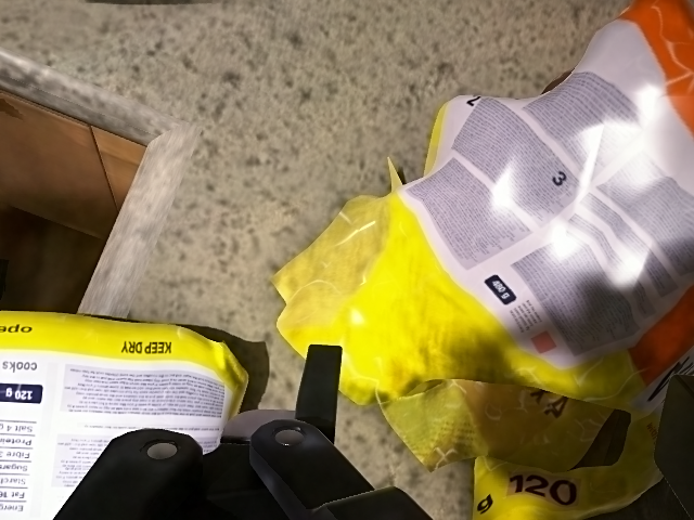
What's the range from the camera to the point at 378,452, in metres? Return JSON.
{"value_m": 0.368}

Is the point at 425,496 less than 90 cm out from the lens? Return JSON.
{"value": true}

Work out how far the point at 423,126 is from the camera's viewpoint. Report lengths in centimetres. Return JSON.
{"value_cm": 39.5}

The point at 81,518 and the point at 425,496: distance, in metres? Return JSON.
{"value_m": 0.299}

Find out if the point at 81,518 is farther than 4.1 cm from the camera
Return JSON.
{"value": true}

